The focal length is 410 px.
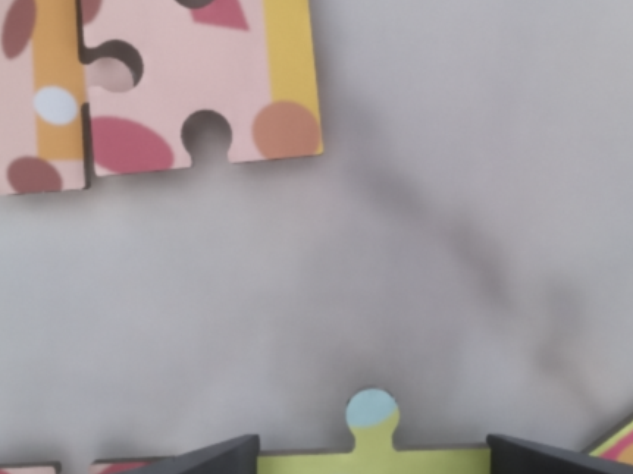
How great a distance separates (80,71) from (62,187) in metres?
0.027

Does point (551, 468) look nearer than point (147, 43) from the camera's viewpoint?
Yes

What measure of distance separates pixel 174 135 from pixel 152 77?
14mm

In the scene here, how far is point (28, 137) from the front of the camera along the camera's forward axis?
0.101 meters

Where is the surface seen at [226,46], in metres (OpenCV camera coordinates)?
(-0.020, -0.043, 0.095)

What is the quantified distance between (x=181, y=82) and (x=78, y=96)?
0.025m

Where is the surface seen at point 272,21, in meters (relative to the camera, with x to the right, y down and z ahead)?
(-0.009, -0.048, 0.094)

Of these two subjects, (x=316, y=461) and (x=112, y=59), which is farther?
(x=112, y=59)

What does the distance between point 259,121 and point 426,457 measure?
0.259 feet

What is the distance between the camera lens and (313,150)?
0.312 feet

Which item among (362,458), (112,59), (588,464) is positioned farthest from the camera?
(112,59)

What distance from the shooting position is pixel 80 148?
100 mm

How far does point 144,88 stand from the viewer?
0.314ft

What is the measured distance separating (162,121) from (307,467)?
0.080 metres

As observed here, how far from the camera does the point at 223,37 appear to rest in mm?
95

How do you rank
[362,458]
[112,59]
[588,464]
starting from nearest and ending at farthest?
[588,464] → [362,458] → [112,59]

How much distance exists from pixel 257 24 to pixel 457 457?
0.328 ft

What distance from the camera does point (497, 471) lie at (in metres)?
0.071

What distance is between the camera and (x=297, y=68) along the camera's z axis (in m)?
0.094

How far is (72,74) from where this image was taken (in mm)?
99

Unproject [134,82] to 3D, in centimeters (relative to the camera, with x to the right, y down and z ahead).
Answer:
(-4.1, -3.5, 9.8)

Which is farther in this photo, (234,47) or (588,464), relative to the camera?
(234,47)

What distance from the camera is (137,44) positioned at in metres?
0.095
